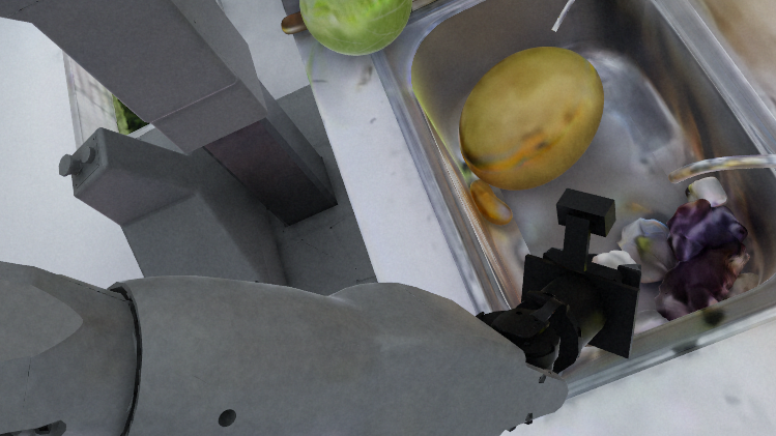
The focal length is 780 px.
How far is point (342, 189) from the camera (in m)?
1.618
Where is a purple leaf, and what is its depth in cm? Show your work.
Position in the image: (708, 286)
Endpoints: (654, 300), (748, 258)
Size in the image = sqrt((748 - 654)^2 + (300 - 258)^2) = 103 px
Actual size ≈ 11.9 cm
Distance = focal length * actual size / size in the image = 780 * 11.9 / 103 = 90.1 cm
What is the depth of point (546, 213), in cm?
106.1
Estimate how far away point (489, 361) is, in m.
0.518
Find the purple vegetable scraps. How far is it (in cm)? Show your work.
Position in the image: (689, 219)
Endpoints: (696, 200), (711, 248)
Size in the image = sqrt((711 - 696)^2 + (248 - 200)^2) = 50 px
Actual size ≈ 6.4 cm
Distance = focal length * actual size / size in the image = 780 * 6.4 / 50 = 99.8 cm
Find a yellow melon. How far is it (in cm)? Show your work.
Position in the image: (563, 108)
Endpoints: (474, 173), (588, 60)
Size in the image = sqrt((588 - 474)^2 + (173 - 60)^2) = 161 px
Actual size ≈ 20.8 cm
Distance = focal length * actual size / size in the image = 780 * 20.8 / 161 = 100.8 cm
